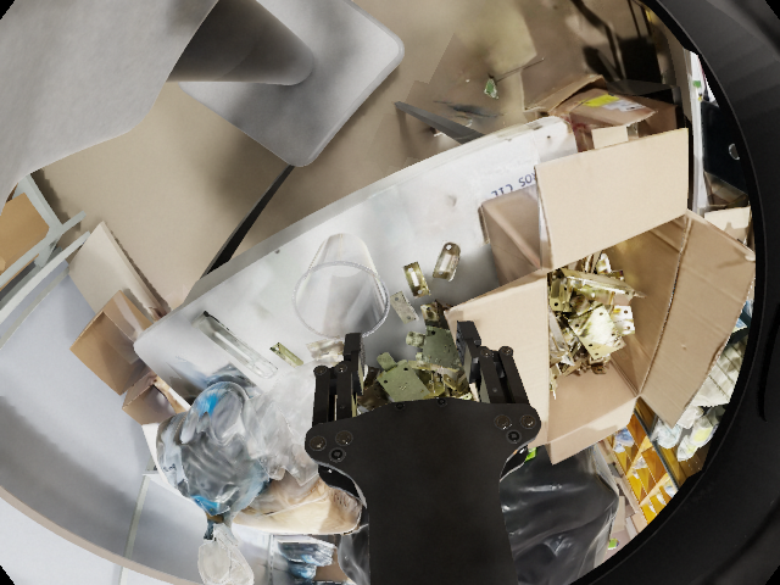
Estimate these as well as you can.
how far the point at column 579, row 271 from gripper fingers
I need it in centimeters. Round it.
21
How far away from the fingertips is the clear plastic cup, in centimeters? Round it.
13
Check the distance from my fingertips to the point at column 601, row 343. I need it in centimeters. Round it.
24
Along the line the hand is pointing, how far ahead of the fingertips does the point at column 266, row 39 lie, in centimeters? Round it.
30
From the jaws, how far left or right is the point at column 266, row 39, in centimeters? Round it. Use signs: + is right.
-15
